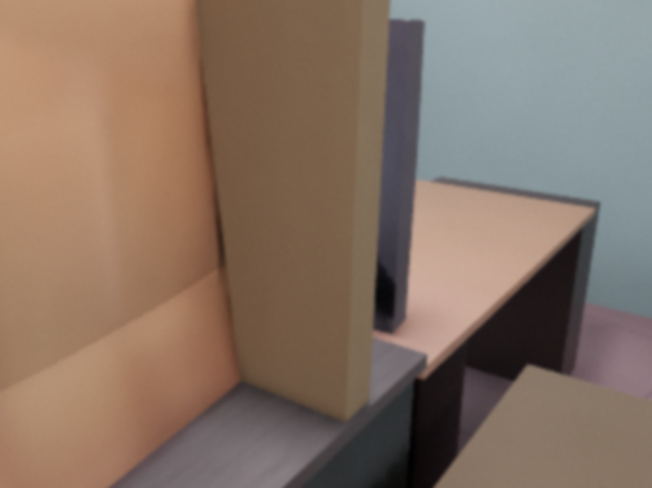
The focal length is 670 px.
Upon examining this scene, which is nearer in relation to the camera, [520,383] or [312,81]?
[312,81]

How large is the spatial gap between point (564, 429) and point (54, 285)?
34.70 inches

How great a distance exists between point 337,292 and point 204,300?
232 mm

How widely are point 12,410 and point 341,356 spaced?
0.427 meters

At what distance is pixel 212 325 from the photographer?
1.040 meters

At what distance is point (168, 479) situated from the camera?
0.847 metres

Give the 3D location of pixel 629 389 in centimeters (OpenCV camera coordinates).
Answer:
(113.1, 54.0, 252.0)

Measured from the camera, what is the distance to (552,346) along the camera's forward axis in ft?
7.956

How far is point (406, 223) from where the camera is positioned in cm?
127.5

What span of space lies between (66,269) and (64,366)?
11.6 centimetres

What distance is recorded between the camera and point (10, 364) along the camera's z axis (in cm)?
72.0

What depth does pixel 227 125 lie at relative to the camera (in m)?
0.955

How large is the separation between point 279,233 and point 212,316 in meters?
0.192

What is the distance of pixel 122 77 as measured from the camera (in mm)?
823

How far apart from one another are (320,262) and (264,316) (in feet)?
0.482

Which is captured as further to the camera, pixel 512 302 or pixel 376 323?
pixel 512 302

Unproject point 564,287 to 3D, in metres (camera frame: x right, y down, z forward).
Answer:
(0.830, 0.150, 2.344)

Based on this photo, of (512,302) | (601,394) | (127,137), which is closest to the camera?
(127,137)

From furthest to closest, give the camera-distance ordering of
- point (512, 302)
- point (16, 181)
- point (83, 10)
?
point (512, 302) → point (83, 10) → point (16, 181)

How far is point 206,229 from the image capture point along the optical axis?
103.1 centimetres

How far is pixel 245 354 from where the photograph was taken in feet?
3.469

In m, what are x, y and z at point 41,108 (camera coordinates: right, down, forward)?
(-0.309, -0.147, 0.715)

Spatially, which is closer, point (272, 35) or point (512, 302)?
point (272, 35)
